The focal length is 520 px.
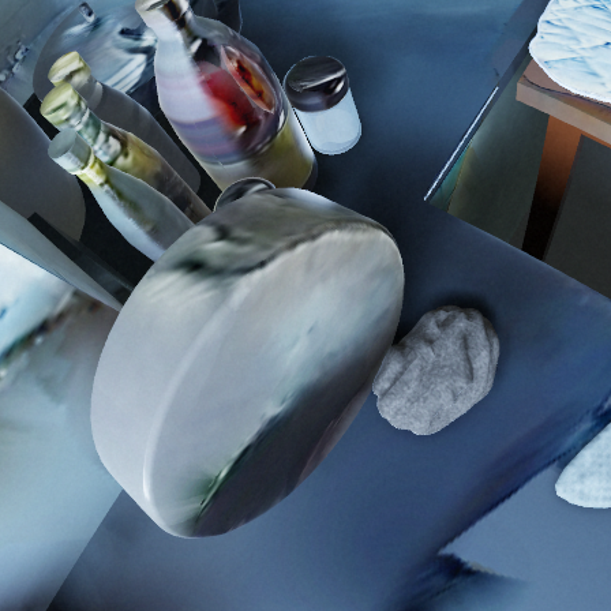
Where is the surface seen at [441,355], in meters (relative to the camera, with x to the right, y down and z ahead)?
(0.122, 0.045, 0.459)

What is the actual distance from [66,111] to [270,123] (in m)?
0.191

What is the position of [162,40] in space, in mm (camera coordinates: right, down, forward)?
(-121, -220, 386)

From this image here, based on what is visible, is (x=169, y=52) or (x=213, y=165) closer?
(x=169, y=52)

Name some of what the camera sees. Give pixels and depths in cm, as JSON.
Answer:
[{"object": "clear jar", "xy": [328, 79], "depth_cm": 51.1}, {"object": "crumpled rag", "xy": [418, 392], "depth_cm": 45.8}]

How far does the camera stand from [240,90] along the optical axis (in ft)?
1.396

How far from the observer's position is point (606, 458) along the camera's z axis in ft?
1.353

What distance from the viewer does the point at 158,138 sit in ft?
1.809

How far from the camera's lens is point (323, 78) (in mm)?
513

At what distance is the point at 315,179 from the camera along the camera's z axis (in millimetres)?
599

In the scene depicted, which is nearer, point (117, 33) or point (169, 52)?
point (169, 52)

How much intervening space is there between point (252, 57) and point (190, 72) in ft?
0.206

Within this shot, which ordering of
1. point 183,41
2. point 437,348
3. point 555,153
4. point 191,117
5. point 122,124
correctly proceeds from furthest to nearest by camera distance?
point 555,153 → point 122,124 → point 437,348 → point 191,117 → point 183,41

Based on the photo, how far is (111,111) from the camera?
1.596ft

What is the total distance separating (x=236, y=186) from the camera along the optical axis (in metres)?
0.498

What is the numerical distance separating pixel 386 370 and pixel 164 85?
325mm

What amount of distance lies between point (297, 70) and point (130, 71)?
0.191 meters

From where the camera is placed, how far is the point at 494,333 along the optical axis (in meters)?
0.461
